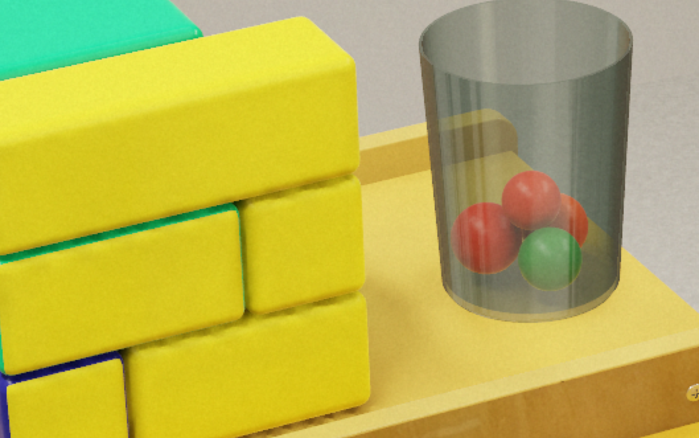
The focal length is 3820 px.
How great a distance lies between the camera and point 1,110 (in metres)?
1.59

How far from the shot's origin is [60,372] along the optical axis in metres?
1.63

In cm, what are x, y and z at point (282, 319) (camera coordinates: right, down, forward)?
(-2.9, 4.4, 166.7)

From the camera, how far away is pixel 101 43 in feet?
5.42

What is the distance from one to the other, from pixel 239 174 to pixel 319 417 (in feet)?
0.44

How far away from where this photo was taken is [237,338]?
1660 mm

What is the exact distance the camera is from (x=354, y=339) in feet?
5.53

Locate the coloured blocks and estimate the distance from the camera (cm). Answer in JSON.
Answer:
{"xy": [126, 146], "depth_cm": 159.8}

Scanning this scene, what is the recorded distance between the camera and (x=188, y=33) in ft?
5.45

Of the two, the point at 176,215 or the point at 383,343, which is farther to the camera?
the point at 383,343

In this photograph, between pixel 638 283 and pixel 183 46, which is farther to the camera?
pixel 638 283

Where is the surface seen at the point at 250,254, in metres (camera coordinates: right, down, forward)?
(-0.043, 0.015, 1.647)

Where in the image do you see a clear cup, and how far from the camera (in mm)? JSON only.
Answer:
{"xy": [526, 187], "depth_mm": 1731}

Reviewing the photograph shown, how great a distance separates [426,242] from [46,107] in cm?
30.7

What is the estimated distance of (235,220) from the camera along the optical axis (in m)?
1.64

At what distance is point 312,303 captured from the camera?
1.67 m

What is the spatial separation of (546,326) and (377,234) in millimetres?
126

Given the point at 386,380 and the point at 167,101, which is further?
the point at 386,380

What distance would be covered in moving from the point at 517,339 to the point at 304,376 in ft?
0.40
